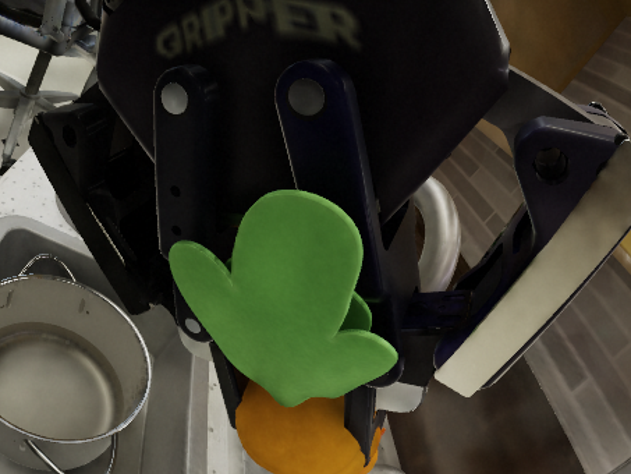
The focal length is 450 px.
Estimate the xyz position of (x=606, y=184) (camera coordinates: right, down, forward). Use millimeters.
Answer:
(43, -9, 58)

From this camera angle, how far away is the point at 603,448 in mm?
191

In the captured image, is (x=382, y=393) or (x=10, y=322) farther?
(x=10, y=322)

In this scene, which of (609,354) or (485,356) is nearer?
(485,356)

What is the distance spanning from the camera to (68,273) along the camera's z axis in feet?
0.989

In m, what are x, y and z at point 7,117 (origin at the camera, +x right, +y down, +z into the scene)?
(-1.085, -0.463, 1.331)

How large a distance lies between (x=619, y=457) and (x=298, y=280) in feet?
0.728

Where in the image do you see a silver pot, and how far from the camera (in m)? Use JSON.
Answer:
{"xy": [43, 392], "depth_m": 0.268}

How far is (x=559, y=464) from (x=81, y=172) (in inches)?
11.45

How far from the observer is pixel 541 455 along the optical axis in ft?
0.798

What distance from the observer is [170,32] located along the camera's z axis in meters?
0.076

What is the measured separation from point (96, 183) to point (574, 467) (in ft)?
0.937

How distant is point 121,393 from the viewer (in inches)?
11.69

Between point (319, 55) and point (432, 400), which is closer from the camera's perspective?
point (319, 55)

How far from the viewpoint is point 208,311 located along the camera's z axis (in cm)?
9.3

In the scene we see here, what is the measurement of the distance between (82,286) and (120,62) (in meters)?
0.255

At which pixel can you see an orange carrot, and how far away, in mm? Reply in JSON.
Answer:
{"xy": [283, 340], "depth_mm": 87}

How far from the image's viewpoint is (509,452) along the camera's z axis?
0.264 m

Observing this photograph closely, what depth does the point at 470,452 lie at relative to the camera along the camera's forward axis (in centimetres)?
29.1
